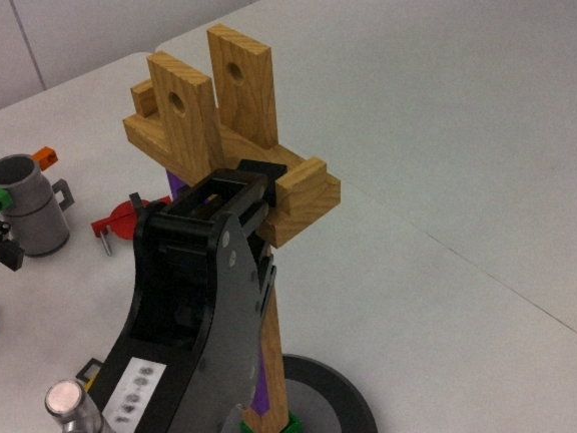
**Which is nearest the camera out of the post at 208,139 and the door at 121,224? Tell me briefly.**
That's the post.

**How far away from the viewer does the grey cylindrical container at 15,174 sit? Tell me briefly.**
Maybe 0.64 m.

**camera to the surface at 88,427 distance pls
Tell me briefly.**
0.13 m, roughly.

**Say which is more distant from the camera: the surface at 168,142 or the surface at 306,427. Tell me briefly.**
The surface at 306,427 lies farther out.

**Tell me the distance from the viewpoint to the surface at 278,170. Tell me briefly.**
Its depth is about 0.23 m.

**Range to the surface at 273,172? Tell me briefly.**
I'd say 0.23 m.

